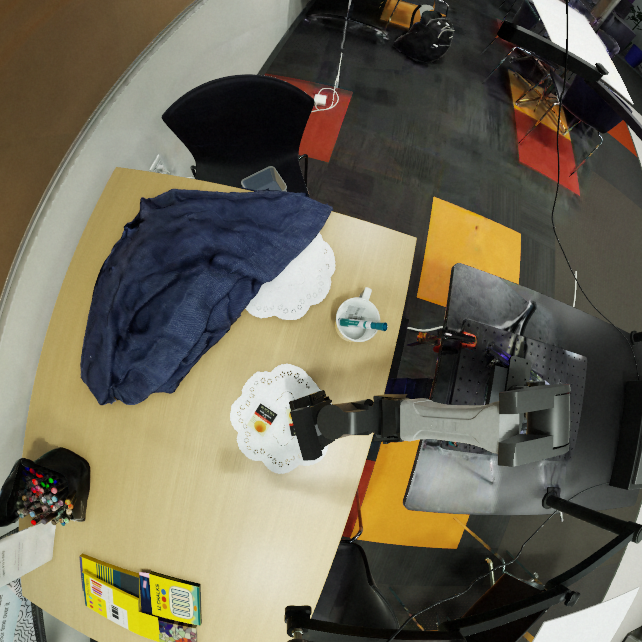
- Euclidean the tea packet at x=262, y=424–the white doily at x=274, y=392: 7.9 cm.
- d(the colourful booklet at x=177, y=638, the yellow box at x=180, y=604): 15.0 cm.
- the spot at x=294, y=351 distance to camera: 76.7 cm.
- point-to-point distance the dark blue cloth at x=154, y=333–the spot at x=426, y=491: 69.9 cm.
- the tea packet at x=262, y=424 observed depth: 72.5 cm.
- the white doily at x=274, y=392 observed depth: 74.5 cm.
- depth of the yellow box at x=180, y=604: 60.0 cm.
